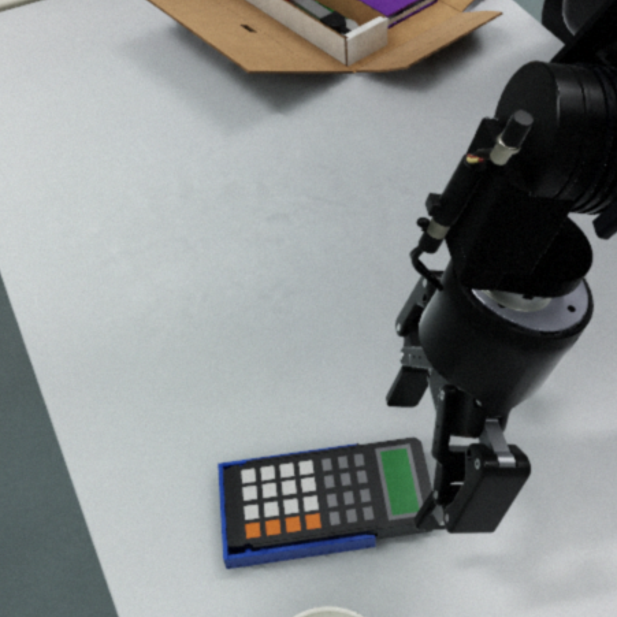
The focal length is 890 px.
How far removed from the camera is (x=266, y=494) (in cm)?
58.3

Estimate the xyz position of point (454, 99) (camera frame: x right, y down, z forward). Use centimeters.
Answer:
(14.4, -20.6, 87.0)

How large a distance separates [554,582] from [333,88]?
0.539 metres

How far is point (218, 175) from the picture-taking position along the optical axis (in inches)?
32.29

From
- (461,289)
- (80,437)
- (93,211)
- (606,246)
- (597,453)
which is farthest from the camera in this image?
(93,211)

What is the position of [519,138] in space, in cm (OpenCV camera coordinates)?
(7.9, -6.4, 33.2)

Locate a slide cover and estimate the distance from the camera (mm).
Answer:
(326, 547), 565 mm

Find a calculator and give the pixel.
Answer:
(263, 519)

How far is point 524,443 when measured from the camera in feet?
2.017

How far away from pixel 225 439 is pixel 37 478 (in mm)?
966

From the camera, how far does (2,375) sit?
64.68 inches

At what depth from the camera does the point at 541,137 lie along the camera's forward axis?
0.344 metres

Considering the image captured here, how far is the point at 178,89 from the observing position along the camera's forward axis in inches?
35.81

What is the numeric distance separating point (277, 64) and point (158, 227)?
0.203 m

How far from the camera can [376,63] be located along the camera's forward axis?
89.8 centimetres

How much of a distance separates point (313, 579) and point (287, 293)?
0.244m

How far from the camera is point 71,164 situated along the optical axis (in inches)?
33.24

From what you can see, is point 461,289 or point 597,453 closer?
point 461,289

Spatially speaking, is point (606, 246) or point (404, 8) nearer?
point (606, 246)
